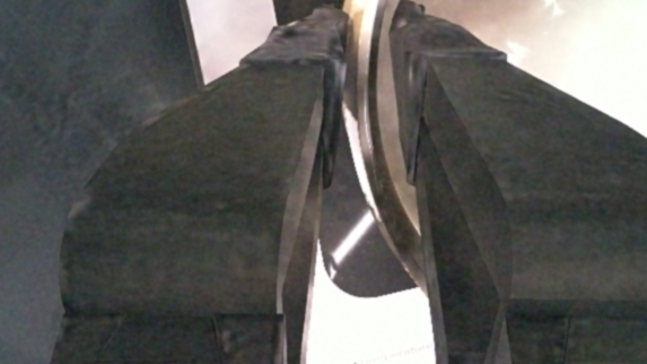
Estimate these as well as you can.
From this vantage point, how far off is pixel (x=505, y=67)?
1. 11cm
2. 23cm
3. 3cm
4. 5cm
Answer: 1
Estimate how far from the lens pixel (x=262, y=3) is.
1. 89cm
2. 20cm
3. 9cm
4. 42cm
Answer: 2
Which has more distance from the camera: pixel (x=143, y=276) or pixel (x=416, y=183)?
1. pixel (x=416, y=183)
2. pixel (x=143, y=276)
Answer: 1
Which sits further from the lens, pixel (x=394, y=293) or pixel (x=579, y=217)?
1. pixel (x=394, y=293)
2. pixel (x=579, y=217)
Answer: 1
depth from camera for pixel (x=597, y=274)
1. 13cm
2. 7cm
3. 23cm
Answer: 2
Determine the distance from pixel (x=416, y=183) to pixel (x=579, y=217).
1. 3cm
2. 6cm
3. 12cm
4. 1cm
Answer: 2
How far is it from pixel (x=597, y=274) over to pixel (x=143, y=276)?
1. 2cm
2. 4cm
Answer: 2
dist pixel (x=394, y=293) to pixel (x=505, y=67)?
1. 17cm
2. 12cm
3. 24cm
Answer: 2
